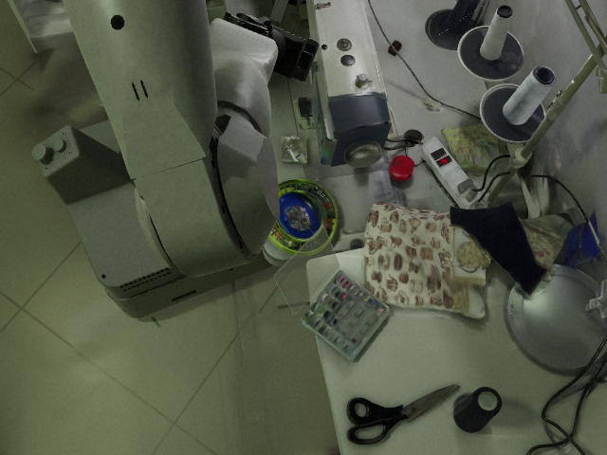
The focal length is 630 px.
Need to know the nearer one: the clear bobbin box at pixel [346, 318] or the black thread cone at pixel [482, 407].

The black thread cone.

Which is nearest the camera out of the surface at [214, 51] and the white power strip at pixel [456, 177]?

The surface at [214, 51].

Estimate the extra distance from the camera to the small clear case at pixel [294, 143] compared with the black-handled scissors at pixel [388, 416].

262 millimeters.

distance camera the cream printed fabric at pixel [460, 276]

1112 millimeters.

Need depth of the surface at [477, 404] from the camera.

941 millimeters.

